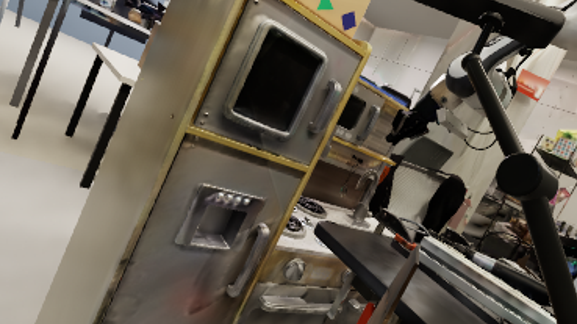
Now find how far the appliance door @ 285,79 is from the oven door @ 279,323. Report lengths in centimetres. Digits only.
60.1
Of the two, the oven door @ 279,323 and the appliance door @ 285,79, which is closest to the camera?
appliance door
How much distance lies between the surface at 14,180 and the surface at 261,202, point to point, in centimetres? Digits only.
150.2
